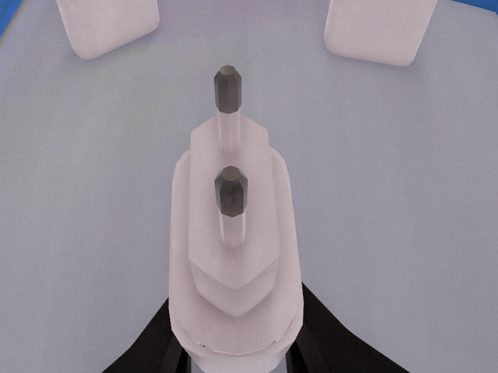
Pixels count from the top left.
How far forward, along the gripper's axis, is the white charger seen at (125, 0) from the tips of the jaws, in centimeters? Answer in JSON.
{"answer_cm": 12.3}
Give the up/down error between the gripper's forward axis and the white charger seen at (125, 0), measured in the wrist camera view. [centimeters] Answer in JSON. Count up as positive.
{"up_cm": 7.0}
By how much, and which way, is the white charger seen at (125, 0) off to the side of the gripper, in centimeters? Answer in JSON. Positive means right.
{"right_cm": -4.9}
